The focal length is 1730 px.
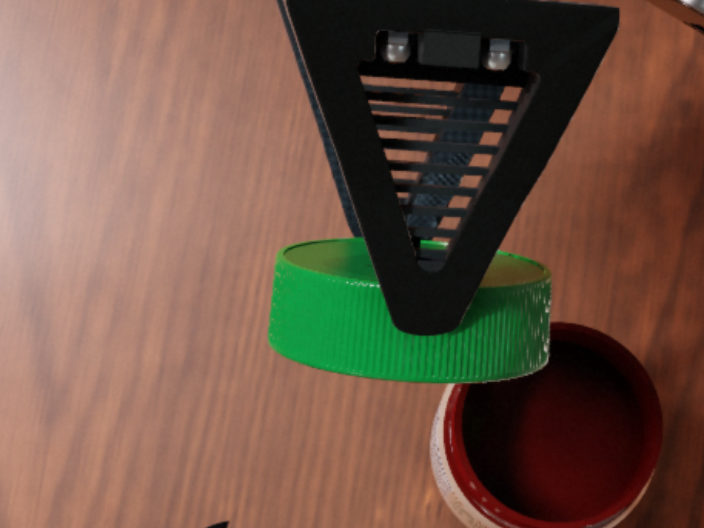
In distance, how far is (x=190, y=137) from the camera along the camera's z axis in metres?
0.590

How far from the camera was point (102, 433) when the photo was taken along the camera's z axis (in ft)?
1.874

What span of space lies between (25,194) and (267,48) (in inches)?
3.78

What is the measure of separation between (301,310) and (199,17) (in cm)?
22.5

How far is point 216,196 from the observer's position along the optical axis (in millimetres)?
586

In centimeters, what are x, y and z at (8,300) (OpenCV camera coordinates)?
(-11.5, 1.2, 58.0)

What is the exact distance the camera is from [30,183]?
1.928ft

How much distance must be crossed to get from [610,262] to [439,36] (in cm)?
24.2

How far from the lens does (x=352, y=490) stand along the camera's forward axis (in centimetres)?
56.7

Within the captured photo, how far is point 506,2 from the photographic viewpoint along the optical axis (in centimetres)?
35.1

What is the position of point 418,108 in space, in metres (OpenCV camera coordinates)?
(0.017, -0.040, 0.448)

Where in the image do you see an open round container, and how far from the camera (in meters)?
(502,447), 0.507 meters

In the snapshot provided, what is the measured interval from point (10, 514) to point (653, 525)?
0.211 m

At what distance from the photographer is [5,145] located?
1.937 ft

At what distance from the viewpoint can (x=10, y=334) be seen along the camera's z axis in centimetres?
57.8
